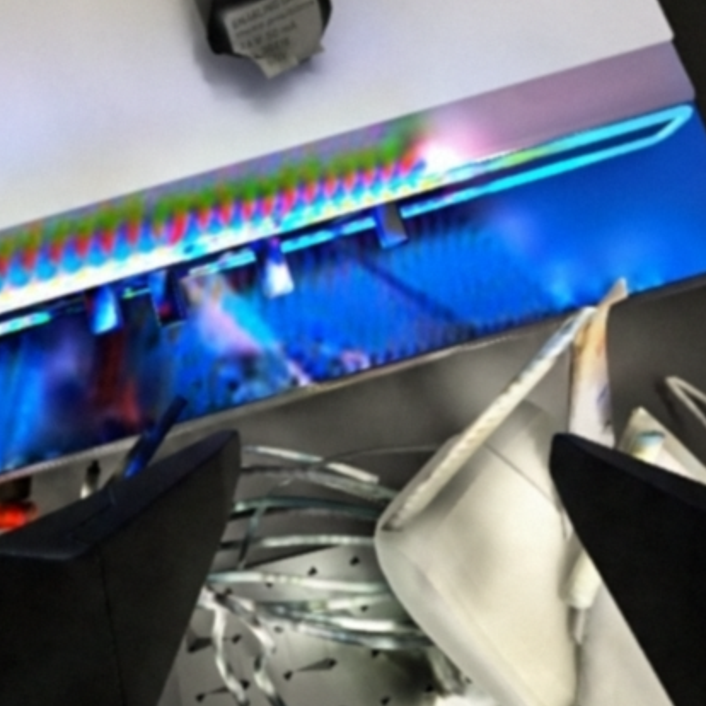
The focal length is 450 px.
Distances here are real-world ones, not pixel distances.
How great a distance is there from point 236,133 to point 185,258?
0.181ft

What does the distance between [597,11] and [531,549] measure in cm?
22.1

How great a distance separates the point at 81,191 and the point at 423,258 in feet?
0.483

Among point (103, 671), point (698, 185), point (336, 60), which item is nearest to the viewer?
point (103, 671)

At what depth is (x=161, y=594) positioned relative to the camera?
7.1 cm

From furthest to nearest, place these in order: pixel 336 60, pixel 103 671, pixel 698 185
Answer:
1. pixel 698 185
2. pixel 336 60
3. pixel 103 671

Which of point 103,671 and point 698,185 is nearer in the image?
point 103,671

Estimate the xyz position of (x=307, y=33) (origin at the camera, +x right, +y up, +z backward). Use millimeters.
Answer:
(-17, 120, -163)

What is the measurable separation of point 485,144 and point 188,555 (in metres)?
0.178

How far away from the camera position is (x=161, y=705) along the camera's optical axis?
10.76 inches

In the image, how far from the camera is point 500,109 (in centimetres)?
18.3

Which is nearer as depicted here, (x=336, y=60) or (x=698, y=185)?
(x=336, y=60)

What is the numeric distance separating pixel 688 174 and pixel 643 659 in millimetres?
208

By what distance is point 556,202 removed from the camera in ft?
0.701

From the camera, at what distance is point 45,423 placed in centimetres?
20.2

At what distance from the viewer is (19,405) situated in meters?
0.202

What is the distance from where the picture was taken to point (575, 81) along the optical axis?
0.605 ft

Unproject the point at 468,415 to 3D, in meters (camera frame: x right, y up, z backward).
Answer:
(0.074, -0.038, -0.293)

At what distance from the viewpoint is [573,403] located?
0.161 meters

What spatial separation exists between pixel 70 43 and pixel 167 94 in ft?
0.161

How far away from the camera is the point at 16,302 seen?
0.575ft

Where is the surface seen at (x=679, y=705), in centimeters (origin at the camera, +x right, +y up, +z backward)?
(5.0, -5.4, -7.2)
